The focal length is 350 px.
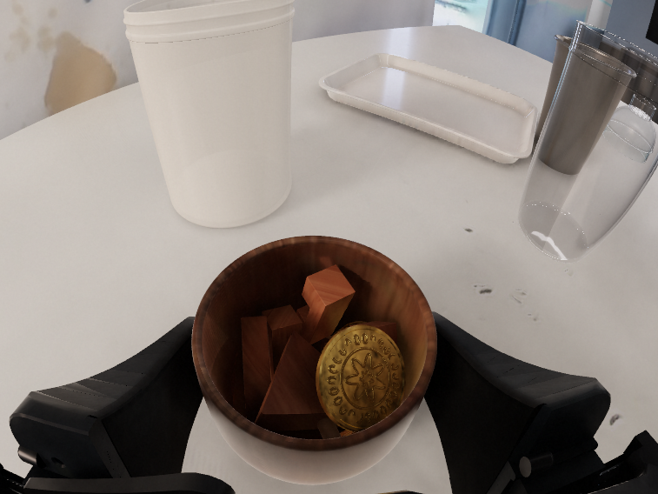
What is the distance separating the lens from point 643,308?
19.6cm

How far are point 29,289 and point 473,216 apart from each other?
32.2 cm

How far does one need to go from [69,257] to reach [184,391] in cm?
17.7

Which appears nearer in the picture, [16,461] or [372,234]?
[16,461]

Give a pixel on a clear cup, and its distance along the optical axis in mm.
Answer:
[608, 115], 140 mm

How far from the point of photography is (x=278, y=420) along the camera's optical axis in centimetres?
9.1

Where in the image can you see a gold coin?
(373, 389)

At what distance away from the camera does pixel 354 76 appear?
405 mm

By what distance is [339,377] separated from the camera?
10.1cm

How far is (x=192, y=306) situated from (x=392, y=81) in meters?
0.368

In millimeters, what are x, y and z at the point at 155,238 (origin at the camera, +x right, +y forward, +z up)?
(-116, 218, 4)

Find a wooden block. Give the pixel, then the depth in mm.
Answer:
[329,300], 111 mm

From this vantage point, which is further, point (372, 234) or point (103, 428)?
point (372, 234)

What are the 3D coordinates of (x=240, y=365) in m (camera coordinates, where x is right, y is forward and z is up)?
(-0.036, 0.140, -0.050)

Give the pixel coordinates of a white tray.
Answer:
[462, 100]

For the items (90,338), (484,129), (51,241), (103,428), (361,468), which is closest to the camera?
(103,428)

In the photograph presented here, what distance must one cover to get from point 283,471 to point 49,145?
1.319 ft

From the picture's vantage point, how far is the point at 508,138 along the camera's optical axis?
33.5 cm

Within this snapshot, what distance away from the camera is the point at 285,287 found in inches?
5.21

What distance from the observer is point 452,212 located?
0.253 metres

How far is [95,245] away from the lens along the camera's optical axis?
20.9 centimetres

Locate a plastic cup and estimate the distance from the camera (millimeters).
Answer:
[208, 110], 162 millimeters
